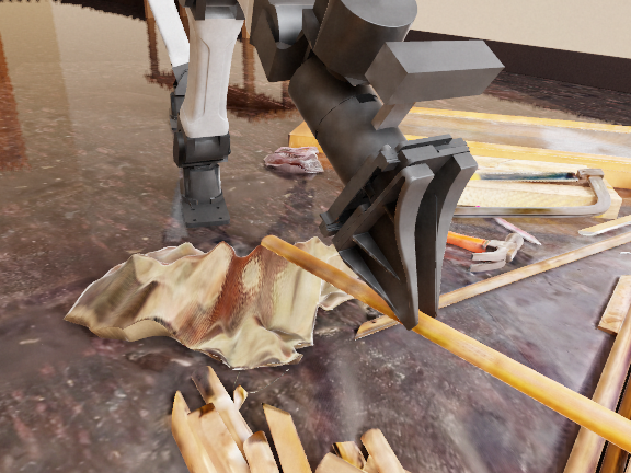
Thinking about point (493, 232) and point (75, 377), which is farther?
point (493, 232)

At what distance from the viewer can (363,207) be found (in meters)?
0.368

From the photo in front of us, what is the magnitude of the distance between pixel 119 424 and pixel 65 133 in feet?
3.144

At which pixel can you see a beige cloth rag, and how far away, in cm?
[253,311], 58.0 cm

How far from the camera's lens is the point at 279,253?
518 millimetres

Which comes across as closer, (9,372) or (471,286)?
(9,372)

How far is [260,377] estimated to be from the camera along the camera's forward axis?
0.521 m

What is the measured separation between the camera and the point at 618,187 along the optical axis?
3.372 ft

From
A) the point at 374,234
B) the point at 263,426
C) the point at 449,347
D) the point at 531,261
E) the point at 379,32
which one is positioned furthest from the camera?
the point at 531,261

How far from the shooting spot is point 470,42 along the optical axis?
0.347 m

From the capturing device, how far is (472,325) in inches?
24.13

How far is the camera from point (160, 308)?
1.855ft

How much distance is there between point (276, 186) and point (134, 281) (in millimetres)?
430

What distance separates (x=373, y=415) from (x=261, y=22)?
14.00 inches

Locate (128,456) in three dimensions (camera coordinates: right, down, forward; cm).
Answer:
(-15.4, 18.1, 43.1)

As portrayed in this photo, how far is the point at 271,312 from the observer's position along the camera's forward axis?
0.591 metres

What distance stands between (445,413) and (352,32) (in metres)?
0.343

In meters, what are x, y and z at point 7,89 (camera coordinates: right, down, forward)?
(-0.954, -0.456, 1.608)
